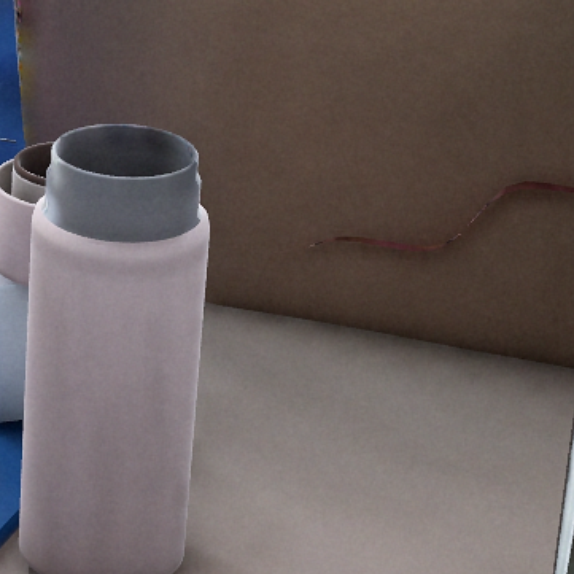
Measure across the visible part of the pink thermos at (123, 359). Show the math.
Actual span: about 6.0 cm
Edges: (27, 353), (198, 364)
Span in the image = sqrt((198 - 27)^2 + (364 - 353)^2) = 171 px
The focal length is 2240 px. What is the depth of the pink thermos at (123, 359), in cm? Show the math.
Depth = focal length * actual span / span in the image = 2240 * 6.0 / 171 = 78.6 cm
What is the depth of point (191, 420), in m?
0.800
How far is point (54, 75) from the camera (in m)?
1.037
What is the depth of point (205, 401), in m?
0.950
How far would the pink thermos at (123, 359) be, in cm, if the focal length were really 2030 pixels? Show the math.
Depth = focal length * actual span / span in the image = 2030 * 6.0 / 171 = 71.2 cm
